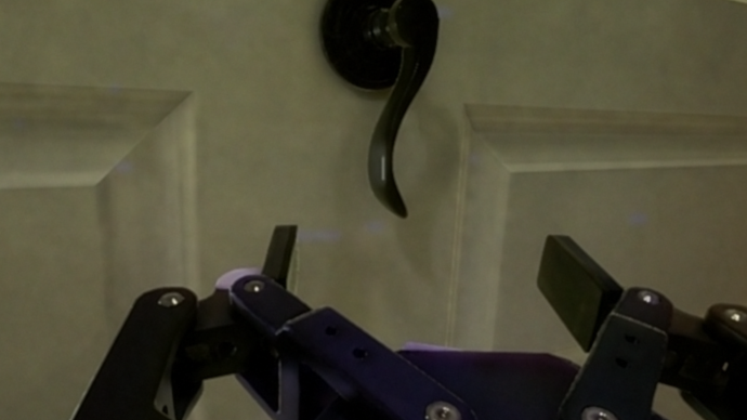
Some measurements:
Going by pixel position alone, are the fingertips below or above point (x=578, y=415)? Above.
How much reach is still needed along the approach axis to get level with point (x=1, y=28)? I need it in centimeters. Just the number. 6.1
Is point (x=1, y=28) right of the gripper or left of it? left
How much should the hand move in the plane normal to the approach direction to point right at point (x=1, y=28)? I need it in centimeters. 17.7 to the left, then 7.6 up
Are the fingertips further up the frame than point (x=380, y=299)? Yes.
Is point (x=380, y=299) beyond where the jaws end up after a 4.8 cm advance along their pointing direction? Yes.
